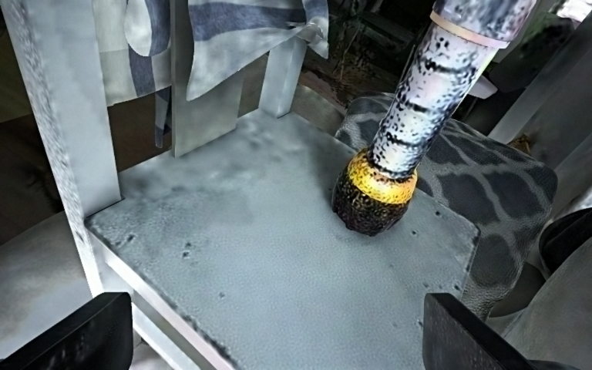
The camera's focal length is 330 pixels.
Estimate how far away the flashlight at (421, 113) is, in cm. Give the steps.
True size: about 16.7 cm
Endpoints: (355, 231), (468, 30)
Apparent size = sqrt((468 - 355)^2 + (231 - 30)^2) = 231 px
Distance from the camera = focal length * true size / apparent size = 330 * 16.7 / 231 = 23.9 cm
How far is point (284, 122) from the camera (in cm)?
39.2
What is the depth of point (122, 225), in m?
0.24
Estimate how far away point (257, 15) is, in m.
0.24
